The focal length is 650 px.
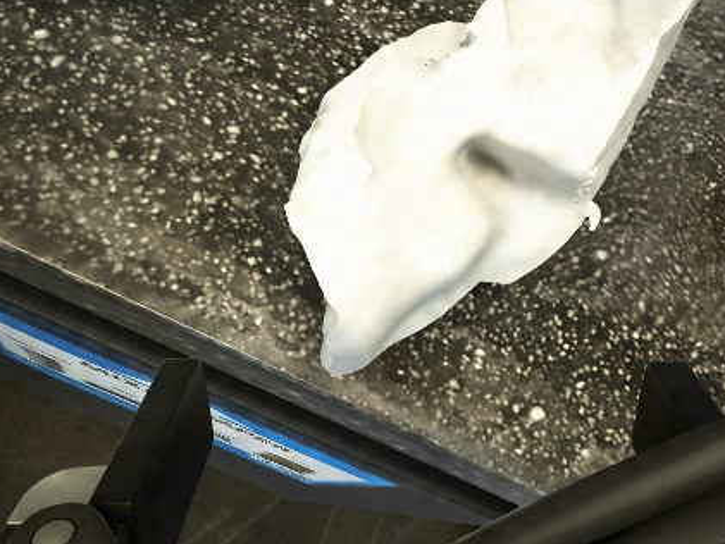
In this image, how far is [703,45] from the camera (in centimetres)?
32.2

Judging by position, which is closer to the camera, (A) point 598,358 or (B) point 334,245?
(B) point 334,245

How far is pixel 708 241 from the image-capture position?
28.4cm

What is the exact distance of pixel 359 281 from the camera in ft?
0.502

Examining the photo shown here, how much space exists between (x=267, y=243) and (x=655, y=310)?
160 mm

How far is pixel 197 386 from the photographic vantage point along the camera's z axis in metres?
0.123

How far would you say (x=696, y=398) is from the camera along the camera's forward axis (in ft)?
0.364

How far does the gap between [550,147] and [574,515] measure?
141 mm

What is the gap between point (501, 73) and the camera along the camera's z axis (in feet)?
0.565

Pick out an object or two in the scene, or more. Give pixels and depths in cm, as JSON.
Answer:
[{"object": "white paper trash", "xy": [402, 236], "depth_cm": 16.1}]

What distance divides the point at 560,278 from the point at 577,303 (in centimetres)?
1.2

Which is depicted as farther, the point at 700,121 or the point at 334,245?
the point at 700,121

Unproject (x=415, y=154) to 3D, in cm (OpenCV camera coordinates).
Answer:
(1.4, -3.0, 16.7)

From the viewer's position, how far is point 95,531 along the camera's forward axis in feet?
0.281

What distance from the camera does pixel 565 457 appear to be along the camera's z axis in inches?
9.04

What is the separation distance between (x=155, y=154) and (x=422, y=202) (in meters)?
0.095

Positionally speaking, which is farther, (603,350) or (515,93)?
(603,350)

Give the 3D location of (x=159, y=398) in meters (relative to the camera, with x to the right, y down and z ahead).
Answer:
(-0.035, 0.022, 0.113)
